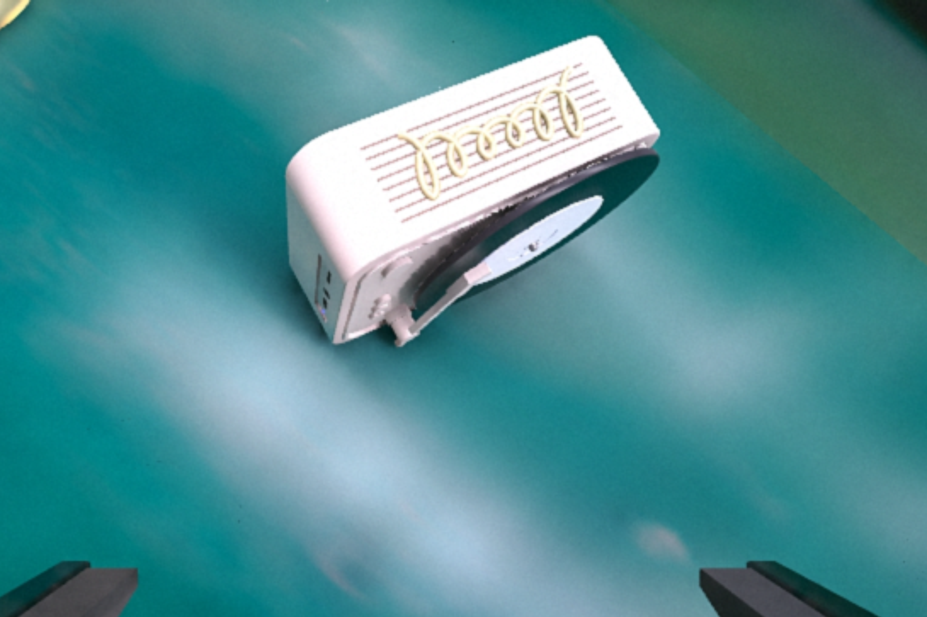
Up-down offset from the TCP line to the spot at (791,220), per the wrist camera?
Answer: Up 11.2 centimetres
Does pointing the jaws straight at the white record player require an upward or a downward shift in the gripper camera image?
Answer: Up
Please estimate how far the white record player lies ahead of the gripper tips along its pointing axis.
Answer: 7.0 centimetres
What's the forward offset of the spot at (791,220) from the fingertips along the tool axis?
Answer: 21.9 centimetres
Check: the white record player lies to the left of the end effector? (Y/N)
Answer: N
